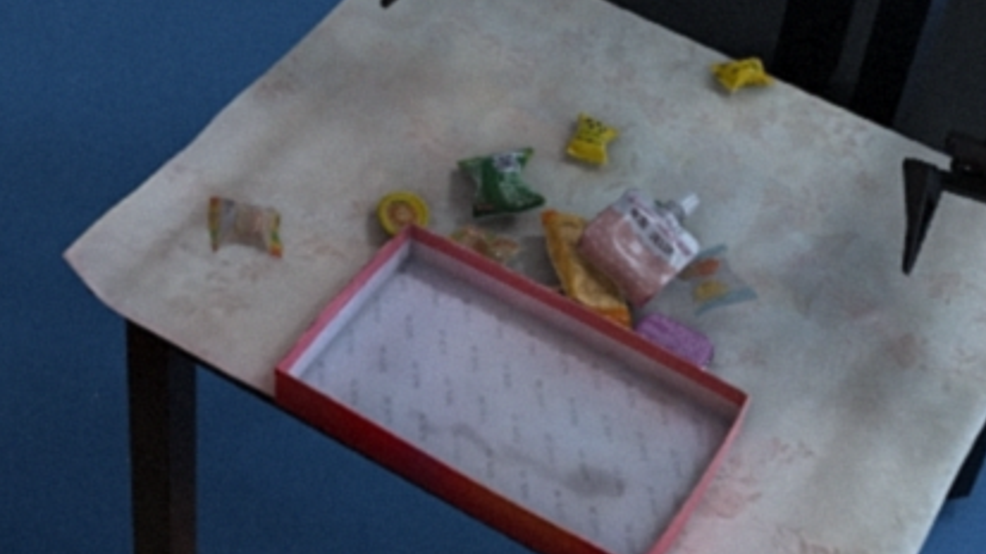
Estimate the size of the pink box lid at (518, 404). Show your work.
Real span: about 29.4 cm
Edges: (330, 303), (697, 501)
Apparent span = sqrt((697 - 330)^2 + (501 - 303)^2) = 417 px
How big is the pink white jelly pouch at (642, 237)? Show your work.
Real span: about 7.1 cm
Edges: (610, 205), (677, 273)
Apparent span = sqrt((677 - 610)^2 + (273 - 205)^2) = 95 px
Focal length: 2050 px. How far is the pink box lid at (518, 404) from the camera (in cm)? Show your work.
Distance from the camera = focal length * real span / apparent span = 2050 * 29.4 / 417 = 144.5 cm
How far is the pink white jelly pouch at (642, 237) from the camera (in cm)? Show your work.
Distance from the camera = focal length * real span / apparent span = 2050 * 7.1 / 95 = 153.2 cm
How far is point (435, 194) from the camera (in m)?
1.587
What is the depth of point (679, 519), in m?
1.354
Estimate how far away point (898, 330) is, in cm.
153.2
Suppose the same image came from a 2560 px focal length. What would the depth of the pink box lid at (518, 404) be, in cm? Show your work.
Distance from the camera = focal length * real span / apparent span = 2560 * 29.4 / 417 = 180.5 cm
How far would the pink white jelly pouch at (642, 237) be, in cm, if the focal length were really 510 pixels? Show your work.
Distance from the camera = focal length * real span / apparent span = 510 * 7.1 / 95 = 38.1 cm
